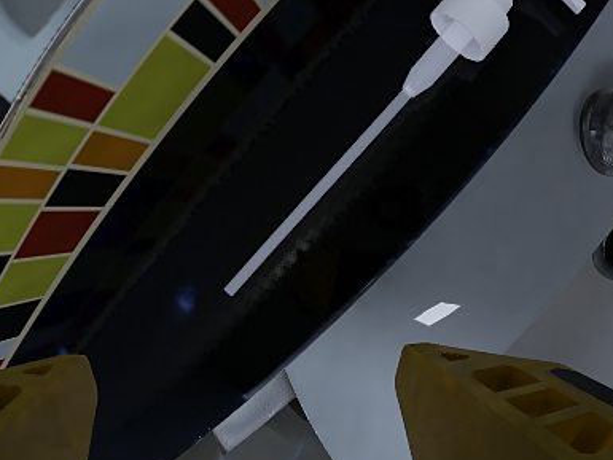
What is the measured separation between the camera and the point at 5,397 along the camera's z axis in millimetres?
64

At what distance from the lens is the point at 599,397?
0.060 m

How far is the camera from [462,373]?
3.02 inches

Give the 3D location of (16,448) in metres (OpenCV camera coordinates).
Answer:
(-0.045, 0.035, 0.051)

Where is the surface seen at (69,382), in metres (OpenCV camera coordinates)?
(-0.048, 0.032, 0.075)

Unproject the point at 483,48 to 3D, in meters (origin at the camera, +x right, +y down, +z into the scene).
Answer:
(0.075, -0.073, 0.158)

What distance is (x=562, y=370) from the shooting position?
7.3cm

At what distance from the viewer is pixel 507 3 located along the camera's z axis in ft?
0.514

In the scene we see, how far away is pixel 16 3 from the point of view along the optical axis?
0.283ft

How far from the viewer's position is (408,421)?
0.093 meters

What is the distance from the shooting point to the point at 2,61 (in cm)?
9.6

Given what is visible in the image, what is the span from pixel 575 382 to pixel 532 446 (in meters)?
0.024

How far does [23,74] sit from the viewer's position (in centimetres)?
10.6
